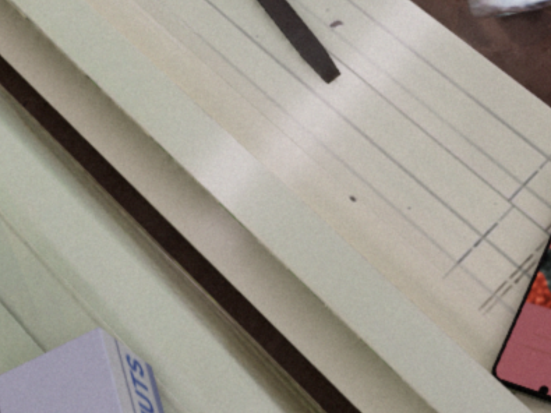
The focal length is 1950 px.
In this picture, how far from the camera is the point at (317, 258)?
Approximately 1.23 m
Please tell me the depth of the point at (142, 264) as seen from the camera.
Approximately 1.37 m
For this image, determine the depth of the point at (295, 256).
Approximately 1.24 m
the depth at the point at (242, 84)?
Approximately 1.40 m
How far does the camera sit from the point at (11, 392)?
Approximately 1.27 m
